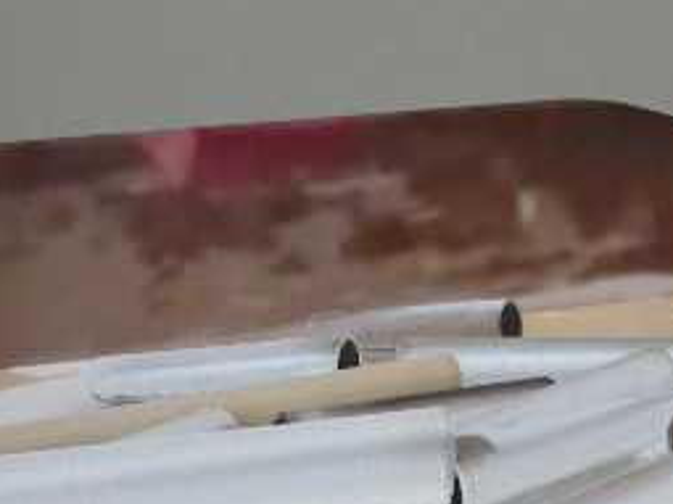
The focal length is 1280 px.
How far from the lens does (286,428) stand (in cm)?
9.5

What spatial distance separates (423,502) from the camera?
9.4 cm

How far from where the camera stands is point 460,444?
0.349 ft

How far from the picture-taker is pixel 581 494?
0.298ft

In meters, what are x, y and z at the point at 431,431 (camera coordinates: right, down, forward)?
(0.007, 0.013, 0.095)

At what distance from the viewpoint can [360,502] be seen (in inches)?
3.67

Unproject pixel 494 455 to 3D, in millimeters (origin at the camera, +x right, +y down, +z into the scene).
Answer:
(13, 17, 107)

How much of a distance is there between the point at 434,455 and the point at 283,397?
1.88 inches

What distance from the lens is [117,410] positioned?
0.134m

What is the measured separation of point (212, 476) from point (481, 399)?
50 mm

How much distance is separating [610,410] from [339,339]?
0.059 m

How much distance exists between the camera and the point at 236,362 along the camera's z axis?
0.176 metres

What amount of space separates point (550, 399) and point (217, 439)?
46 millimetres

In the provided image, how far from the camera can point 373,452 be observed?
0.094 m

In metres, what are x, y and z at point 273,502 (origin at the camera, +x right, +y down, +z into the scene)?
(-0.004, 0.017, 0.092)

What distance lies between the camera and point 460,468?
10.4 cm
